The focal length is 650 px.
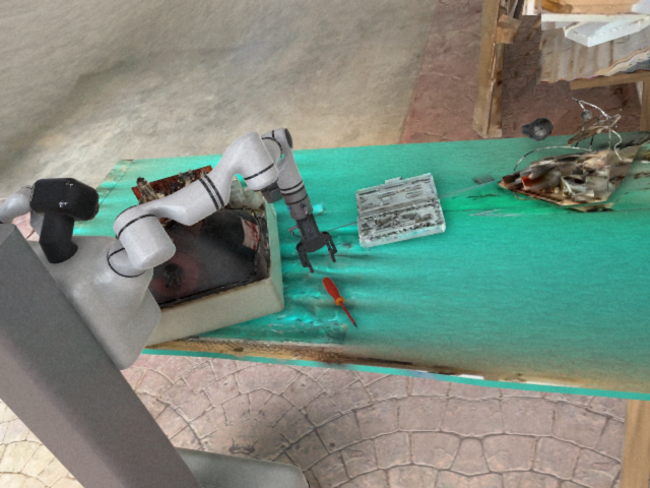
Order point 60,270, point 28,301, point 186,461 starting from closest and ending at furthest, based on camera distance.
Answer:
point 28,301
point 60,270
point 186,461

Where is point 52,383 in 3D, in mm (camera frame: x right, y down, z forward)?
(-508, 260, 1195)

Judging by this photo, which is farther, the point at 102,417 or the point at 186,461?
the point at 186,461

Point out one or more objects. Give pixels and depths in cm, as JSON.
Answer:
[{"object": "grey socket case", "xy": [388, 202], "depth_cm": 191.1}, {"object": "electronic scrap", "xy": [562, 174], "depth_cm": 182.4}]

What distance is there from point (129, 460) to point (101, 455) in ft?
0.285

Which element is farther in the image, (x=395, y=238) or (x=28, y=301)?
(x=395, y=238)

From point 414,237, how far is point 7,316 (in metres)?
1.061

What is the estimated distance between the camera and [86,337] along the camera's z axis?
4.198 ft

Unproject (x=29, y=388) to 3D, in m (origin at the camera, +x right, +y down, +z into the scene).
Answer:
(-0.551, 0.271, 1.198)

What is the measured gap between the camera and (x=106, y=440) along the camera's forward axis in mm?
1334

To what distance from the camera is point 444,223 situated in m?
1.765

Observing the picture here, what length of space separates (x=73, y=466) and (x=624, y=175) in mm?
1545

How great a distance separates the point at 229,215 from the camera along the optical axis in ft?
5.946

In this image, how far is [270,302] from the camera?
66.03 inches

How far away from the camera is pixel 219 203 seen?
123.3 centimetres

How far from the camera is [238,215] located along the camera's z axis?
71.95 inches

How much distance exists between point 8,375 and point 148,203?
16.11 inches

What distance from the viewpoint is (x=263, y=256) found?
5.868 ft
